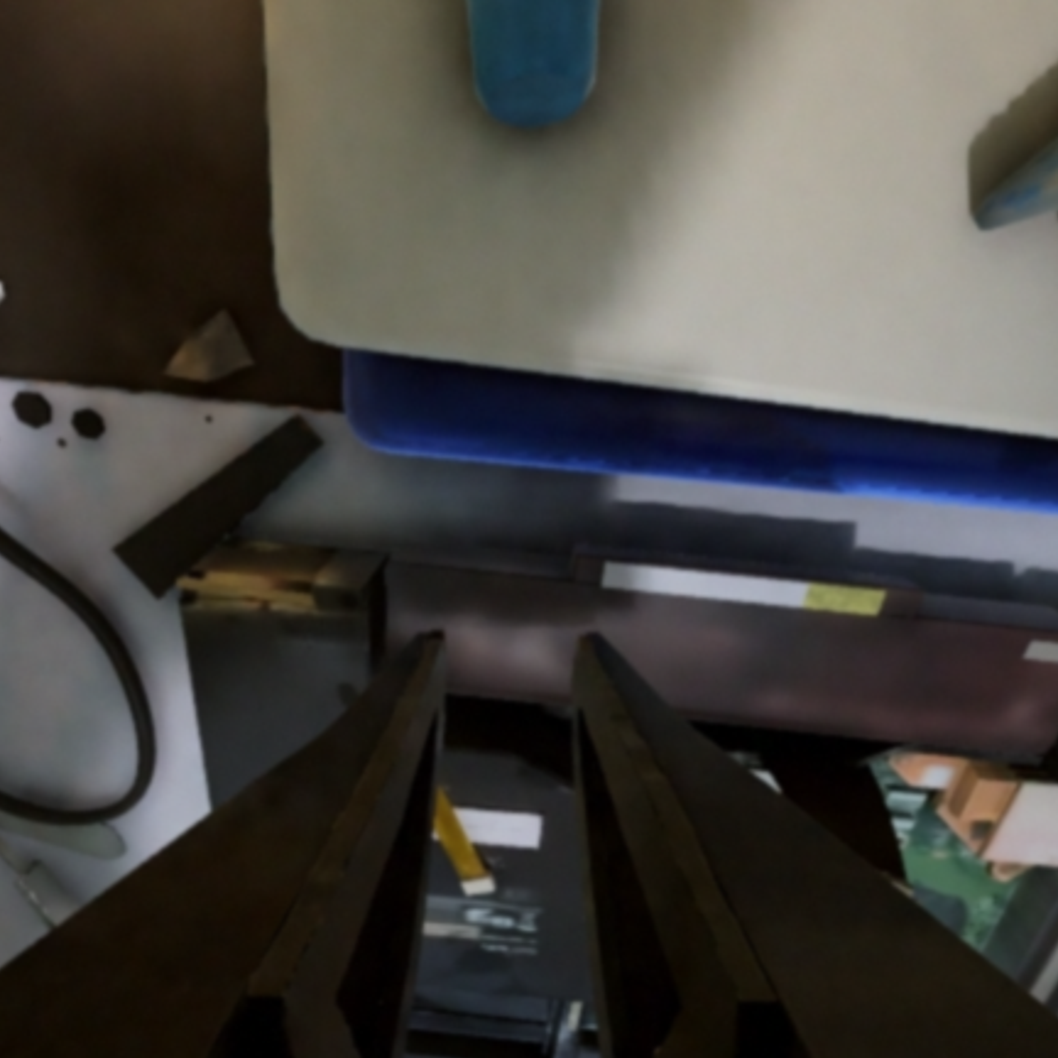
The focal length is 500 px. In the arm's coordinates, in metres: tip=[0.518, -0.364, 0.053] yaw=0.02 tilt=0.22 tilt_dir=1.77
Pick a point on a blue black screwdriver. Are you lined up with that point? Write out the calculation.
Blue black screwdriver: at (552, 8)
Spot straight below the gripper: (517, 537)
Error right in the image ≈ 0.003 m
Error up in the image ≈ 0.097 m
Image right, in the arm's axes = (cos(yaw), sin(yaw)) = (cos(0.02), sin(0.02)) = (1.000, 0.020)
Image up, in the arm's axes = (-sin(yaw), cos(yaw)) = (-0.020, 1.000)
Move = error right * image right + error up * image up = 0.003 * (1.000, 0.020) + 0.097 * (-0.020, 1.000) = (0.001, 0.097) m
New position = tip + move = (0.518, -0.364) + (0.001, 0.097) = (0.519, -0.267) m
Length of the move = sqrt(0.001^2 + 0.097^2) = 0.097 m
Lined up (within 0.02 m)? 0.097 >= 0.02, so no
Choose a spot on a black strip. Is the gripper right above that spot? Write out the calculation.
Black strip: at (209, 515)
Spot straight below the gripper: (517, 537)
Error right in the image ≈ -0.100 m
Error up in the image ≈ 0.005 m
Image right, in the arm's axes = (cos(yaw), sin(yaw)) = (cos(0.02), sin(0.02)) = (1.000, 0.020)
Image up, in the arm's axes = (-sin(yaw), cos(yaw)) = (-0.020, 1.000)
Move = error right * image right + error up * image up = -0.100 * (1.000, 0.020) + 0.005 * (-0.020, 1.000) = (-0.100, 0.003) m
New position = tip + move = (0.518, -0.364) + (-0.100, 0.003) = (0.418, -0.361) m
Length of the move = sqrt((-0.100)^2 + 0.003^2) = 0.100 m
Lined up (within 0.02 m)? 0.100 >= 0.02, so no
